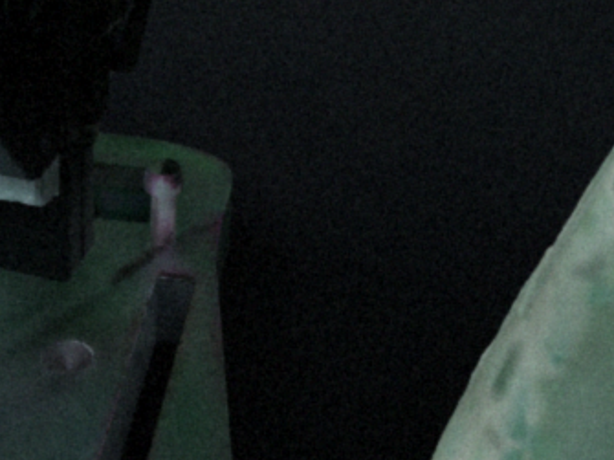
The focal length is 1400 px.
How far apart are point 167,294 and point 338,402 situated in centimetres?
5.5

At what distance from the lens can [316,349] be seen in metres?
0.398

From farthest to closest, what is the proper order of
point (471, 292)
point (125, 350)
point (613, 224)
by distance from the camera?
1. point (471, 292)
2. point (125, 350)
3. point (613, 224)

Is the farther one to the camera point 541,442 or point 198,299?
point 198,299

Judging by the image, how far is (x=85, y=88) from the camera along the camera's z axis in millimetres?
334

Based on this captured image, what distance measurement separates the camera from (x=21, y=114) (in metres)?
0.294

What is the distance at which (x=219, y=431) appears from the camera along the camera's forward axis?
0.333 m

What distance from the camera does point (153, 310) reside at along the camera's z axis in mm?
381

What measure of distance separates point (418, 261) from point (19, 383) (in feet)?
0.477

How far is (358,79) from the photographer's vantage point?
53.5 centimetres

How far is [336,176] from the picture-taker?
1.560 ft

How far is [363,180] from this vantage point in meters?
0.475

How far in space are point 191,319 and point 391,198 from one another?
119mm

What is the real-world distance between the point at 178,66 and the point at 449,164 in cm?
11.5

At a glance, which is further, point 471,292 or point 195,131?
point 195,131

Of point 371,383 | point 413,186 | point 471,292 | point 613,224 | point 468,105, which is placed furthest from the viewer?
point 468,105

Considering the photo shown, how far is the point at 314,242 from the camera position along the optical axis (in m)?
0.442

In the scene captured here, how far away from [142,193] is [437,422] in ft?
0.392

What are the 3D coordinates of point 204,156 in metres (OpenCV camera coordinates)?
(-0.032, -0.023, 0.436)

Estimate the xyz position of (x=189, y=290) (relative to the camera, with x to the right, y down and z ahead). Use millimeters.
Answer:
(-32, 17, 384)

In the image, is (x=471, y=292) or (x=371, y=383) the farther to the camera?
(x=471, y=292)

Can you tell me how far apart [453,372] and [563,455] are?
205 millimetres

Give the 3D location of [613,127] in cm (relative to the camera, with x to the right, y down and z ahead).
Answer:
(11.1, -3.7, 51.7)
